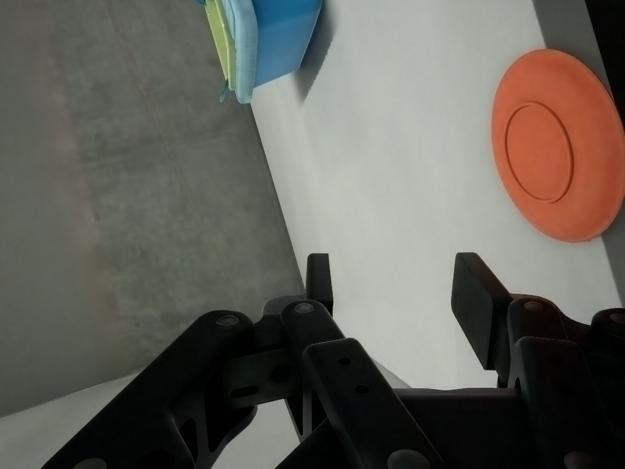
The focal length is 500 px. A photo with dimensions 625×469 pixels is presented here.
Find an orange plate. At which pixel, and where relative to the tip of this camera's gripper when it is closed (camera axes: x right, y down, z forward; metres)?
[557, 171], offset (0.092, -0.044, 0.069)

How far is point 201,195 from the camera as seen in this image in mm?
1411

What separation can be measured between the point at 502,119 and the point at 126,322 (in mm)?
1293

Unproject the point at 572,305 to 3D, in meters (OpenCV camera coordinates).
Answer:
(0.142, 0.039, 0.273)

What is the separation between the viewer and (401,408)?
0.268ft

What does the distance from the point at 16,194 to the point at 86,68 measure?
15.34 inches

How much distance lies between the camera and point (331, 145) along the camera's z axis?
67.7cm

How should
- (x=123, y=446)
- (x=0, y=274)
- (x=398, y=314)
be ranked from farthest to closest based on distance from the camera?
(x=0, y=274) > (x=398, y=314) > (x=123, y=446)

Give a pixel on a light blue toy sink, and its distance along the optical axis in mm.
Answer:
(240, 17), 485 mm

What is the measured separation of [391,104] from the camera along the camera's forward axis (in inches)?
17.16

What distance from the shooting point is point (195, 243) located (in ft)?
4.608

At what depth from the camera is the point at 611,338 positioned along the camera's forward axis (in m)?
0.114

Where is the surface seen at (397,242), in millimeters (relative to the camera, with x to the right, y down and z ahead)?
(90, 9, 528)

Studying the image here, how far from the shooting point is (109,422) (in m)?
0.086

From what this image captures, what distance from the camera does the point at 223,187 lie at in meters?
1.421

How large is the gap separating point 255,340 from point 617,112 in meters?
0.180

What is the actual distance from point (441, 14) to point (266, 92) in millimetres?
816

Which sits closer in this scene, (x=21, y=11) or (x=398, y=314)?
(x=398, y=314)

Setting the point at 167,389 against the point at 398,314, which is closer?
the point at 167,389
